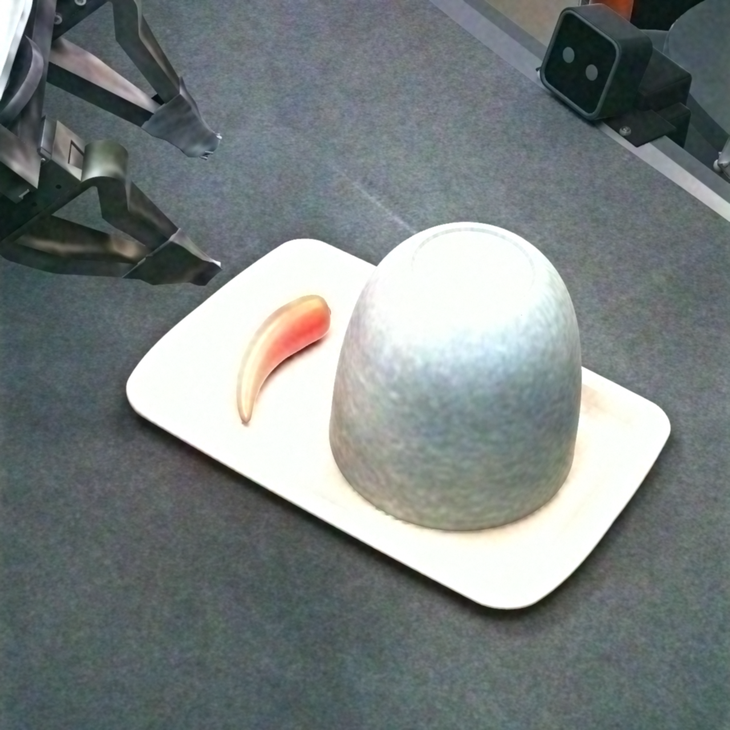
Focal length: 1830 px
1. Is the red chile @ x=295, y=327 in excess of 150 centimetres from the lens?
no
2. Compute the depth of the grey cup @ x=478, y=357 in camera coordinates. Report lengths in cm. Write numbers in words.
seventy centimetres
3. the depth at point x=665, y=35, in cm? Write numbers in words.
one hundred fifty-five centimetres
